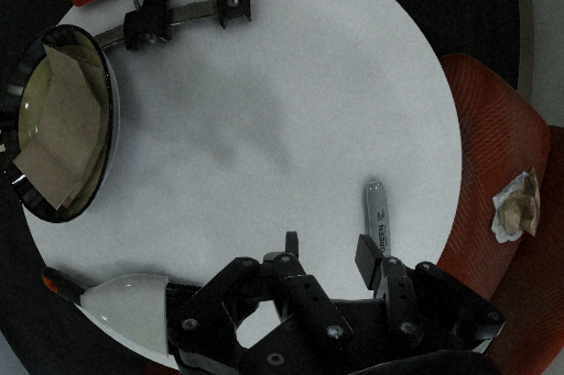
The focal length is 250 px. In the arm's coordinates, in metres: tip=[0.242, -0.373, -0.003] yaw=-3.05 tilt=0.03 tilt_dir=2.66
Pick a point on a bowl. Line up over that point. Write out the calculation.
Bowl: pixel (12, 133)
Going straight down, the gripper lands at: (312, 208)
Offset right in the picture ≈ -0.353 m
Offset up in the picture ≈ 0.095 m
Picture right, in the arm's axes = (cos(yaw), sin(yaw)) = (cos(-3.05), sin(-3.05)) = (-0.996, -0.091)
Picture up, in the arm's axes = (-sin(yaw), cos(yaw)) = (0.091, -0.996)
Move = offset right * picture right + offset up * picture up = -0.353 * (-0.996, -0.091) + 0.095 * (0.091, -0.996) = (0.360, -0.062) m
Goal = tip + move = (0.242, -0.373) + (0.360, -0.062) = (0.602, -0.435) m
Length of the move = sqrt(0.360^2 + (-0.062)^2) = 0.365 m
Already lined up (within 0.02 m)? 0.365 >= 0.02, so no
